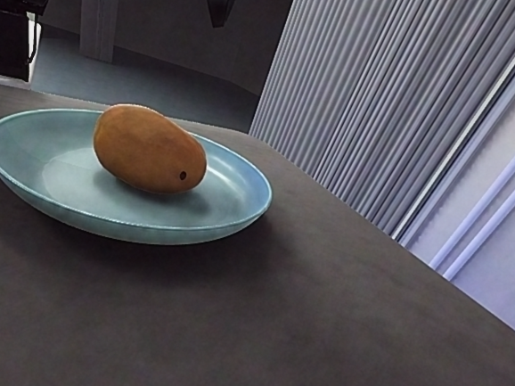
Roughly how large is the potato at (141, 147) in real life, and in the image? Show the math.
Physical size ≈ 8.5 cm
Endpoints: (96, 122), (202, 180)
Size in the image = √((202 - 96)² + (180 - 122)²) = 121 px
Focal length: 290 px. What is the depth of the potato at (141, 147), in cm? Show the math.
Distance from the camera = focal length · physical size / size in the image = 290 · 8.5 / 121 = 20.4 cm
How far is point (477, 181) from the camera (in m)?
0.80
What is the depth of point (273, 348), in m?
0.14
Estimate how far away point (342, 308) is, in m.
0.18
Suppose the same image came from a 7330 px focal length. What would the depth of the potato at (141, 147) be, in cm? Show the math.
Distance from the camera = focal length · physical size / size in the image = 7330 · 8.5 / 121 = 514.9 cm
